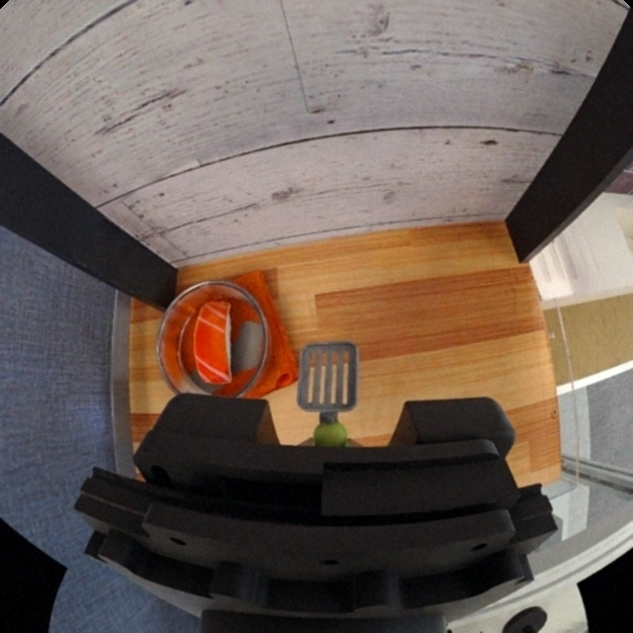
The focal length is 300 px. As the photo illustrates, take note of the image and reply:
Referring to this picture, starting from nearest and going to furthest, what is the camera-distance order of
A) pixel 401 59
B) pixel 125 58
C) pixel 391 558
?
pixel 391 558, pixel 125 58, pixel 401 59

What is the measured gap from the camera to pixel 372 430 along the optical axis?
222 millimetres

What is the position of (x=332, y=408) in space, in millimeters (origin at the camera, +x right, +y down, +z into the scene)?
(8, 48, 152)

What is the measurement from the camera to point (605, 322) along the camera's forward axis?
0.309 meters

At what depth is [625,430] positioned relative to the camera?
588mm

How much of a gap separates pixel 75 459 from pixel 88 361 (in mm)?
111

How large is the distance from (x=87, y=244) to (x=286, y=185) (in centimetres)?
14.1

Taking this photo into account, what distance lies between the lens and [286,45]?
0.295ft

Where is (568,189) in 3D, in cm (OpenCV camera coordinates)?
(17.0, -8.6, 14.3)

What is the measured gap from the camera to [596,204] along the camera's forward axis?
233mm

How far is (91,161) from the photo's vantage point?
12.7 centimetres

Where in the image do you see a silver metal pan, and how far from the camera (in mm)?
(169, 341), 239 mm

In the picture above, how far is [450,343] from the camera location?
0.229m

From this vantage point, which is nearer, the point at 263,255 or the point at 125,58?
the point at 125,58

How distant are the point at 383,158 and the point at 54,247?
206 mm

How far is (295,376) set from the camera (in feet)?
0.760

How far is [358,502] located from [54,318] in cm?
33.7

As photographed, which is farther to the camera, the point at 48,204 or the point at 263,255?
the point at 263,255
